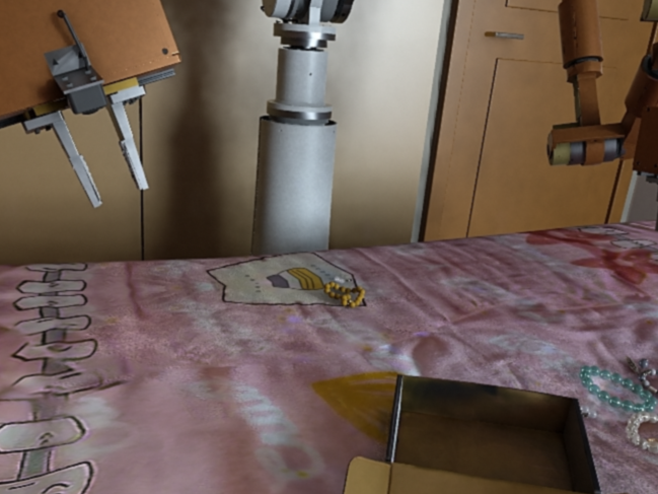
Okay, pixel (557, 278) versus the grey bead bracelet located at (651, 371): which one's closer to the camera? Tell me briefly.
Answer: Going with the grey bead bracelet located at (651, 371).
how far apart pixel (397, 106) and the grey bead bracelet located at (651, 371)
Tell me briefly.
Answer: Somewhere around 1.18 m.
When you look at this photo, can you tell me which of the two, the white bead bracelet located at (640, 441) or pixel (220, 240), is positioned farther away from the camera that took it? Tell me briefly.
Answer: That's pixel (220, 240).
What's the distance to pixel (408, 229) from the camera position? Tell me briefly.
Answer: Approximately 1.85 m.
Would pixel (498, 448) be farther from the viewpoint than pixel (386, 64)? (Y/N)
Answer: N.
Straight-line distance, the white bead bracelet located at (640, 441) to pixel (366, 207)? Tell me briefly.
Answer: Estimated: 1.27 m.
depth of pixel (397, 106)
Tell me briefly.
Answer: I'd estimate 1.70 m.
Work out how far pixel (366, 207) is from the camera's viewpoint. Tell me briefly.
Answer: I'd estimate 1.77 m.
